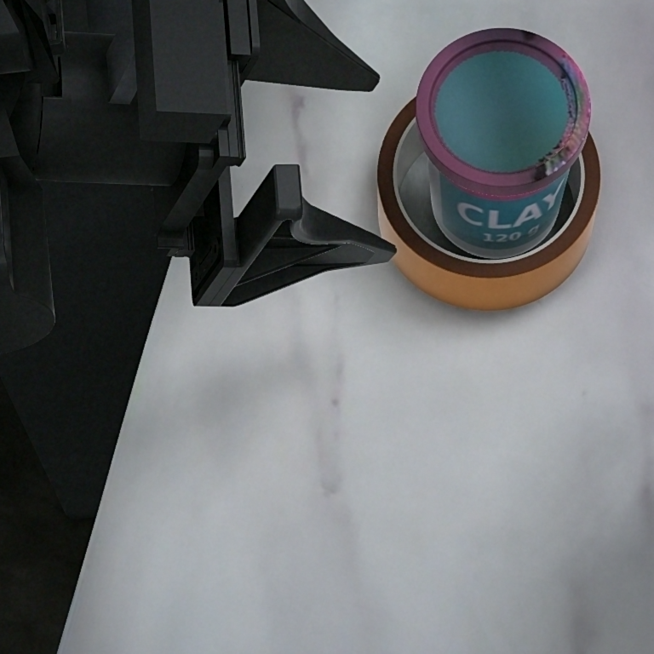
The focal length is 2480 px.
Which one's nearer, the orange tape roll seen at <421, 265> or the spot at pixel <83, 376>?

The orange tape roll seen at <421, 265>.

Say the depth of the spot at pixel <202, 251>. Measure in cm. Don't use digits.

Ninety-eight centimetres.

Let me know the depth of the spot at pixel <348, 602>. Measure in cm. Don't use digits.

One hundred four centimetres.

